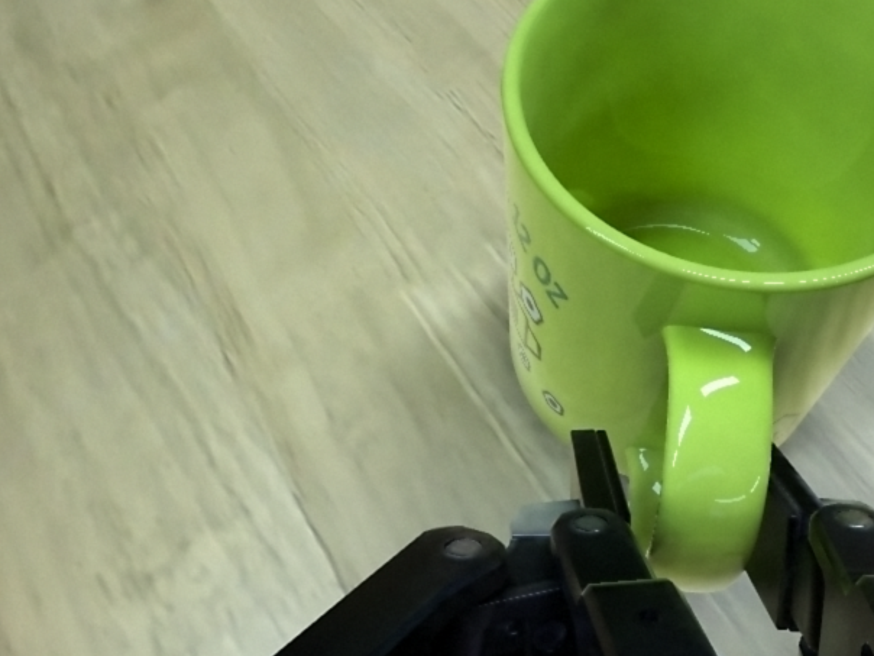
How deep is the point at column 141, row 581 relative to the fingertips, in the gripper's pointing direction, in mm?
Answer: 25 millimeters
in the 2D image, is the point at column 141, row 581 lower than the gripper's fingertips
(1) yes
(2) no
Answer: (1)
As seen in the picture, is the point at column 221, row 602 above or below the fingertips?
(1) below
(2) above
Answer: (1)
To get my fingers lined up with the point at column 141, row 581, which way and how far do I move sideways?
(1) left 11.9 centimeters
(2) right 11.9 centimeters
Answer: (1)
